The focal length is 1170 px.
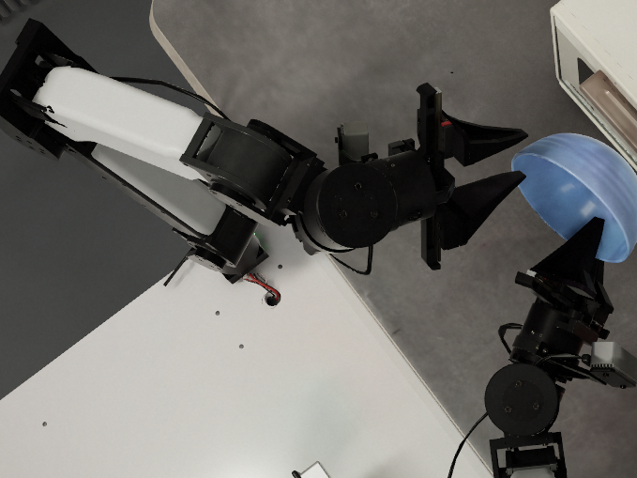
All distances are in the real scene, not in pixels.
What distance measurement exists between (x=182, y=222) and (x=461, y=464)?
39.7 centimetres

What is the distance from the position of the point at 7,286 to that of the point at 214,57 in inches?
39.31

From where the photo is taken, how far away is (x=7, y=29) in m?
2.47

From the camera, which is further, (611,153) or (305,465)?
(305,465)

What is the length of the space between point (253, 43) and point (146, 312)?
361 millimetres

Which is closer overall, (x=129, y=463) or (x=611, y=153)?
(x=611, y=153)

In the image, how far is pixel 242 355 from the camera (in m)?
1.35

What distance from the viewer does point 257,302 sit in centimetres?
136.5

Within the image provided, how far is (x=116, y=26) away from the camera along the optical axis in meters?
2.41

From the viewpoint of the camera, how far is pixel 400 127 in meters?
1.40

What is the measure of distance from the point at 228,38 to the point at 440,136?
24.20 inches

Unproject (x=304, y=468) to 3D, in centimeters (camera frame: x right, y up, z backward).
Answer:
(-1.5, -25.3, -129.4)

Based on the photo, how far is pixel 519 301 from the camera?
130.3cm

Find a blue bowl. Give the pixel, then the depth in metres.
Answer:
[579, 170], 0.974 metres

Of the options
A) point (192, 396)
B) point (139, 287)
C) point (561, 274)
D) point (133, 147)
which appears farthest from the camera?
point (139, 287)

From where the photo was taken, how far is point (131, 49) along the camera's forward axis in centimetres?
239.1

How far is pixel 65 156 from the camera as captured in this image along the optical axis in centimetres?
235.3

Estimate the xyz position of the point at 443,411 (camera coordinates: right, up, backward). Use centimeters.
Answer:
(13.7, -19.0, -128.6)
